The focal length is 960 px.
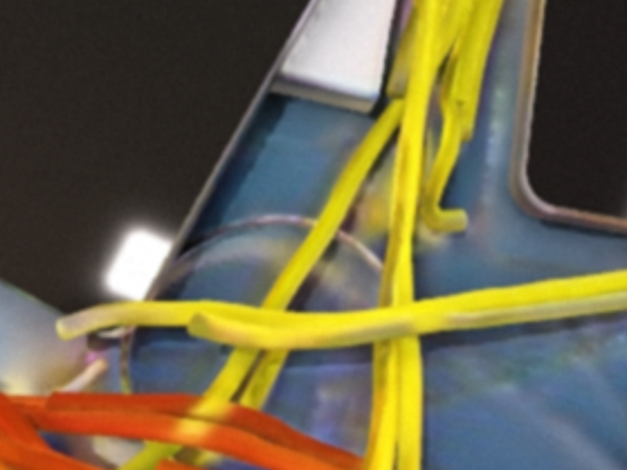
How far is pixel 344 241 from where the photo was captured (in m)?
0.287

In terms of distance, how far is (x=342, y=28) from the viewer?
28.3 cm

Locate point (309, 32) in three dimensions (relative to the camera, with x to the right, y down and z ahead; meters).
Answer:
(-0.001, -0.060, 0.282)

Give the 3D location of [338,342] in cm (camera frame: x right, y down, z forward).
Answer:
(0.7, 2.8, 25.4)

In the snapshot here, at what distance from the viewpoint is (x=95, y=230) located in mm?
268

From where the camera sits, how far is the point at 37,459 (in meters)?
0.240

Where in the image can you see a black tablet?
(66, 79)

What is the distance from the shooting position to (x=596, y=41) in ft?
0.946

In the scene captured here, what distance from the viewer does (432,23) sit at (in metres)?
0.286

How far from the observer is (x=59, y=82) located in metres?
0.272

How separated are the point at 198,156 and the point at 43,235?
46 mm

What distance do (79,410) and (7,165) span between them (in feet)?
0.230

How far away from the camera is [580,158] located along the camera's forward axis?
284mm
